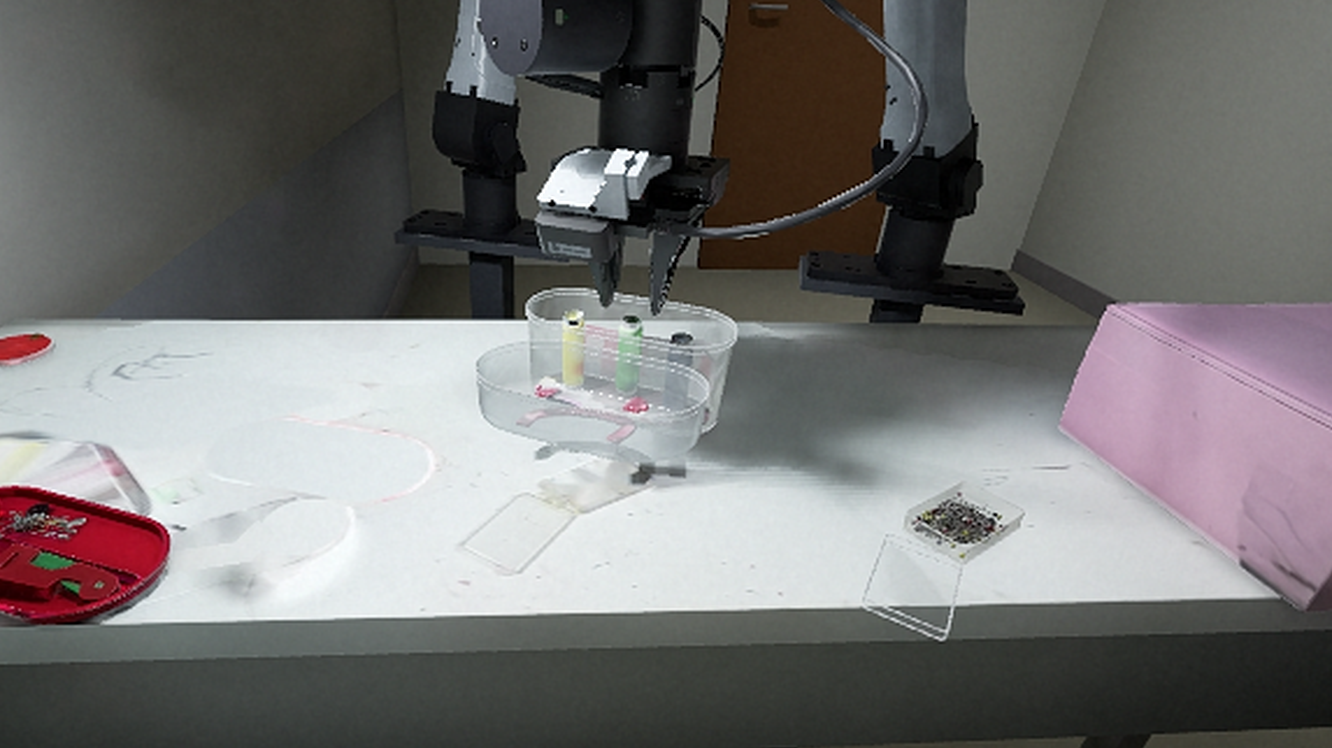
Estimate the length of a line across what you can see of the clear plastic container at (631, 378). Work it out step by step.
Physical span ≈ 15.6 cm
Opposite edges: (491, 350), (720, 396)
Apparent span = √((720 − 491)² + (396 − 350)²) = 234 px
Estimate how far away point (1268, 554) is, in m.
0.37
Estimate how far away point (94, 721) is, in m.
0.39
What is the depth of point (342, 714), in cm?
39.5
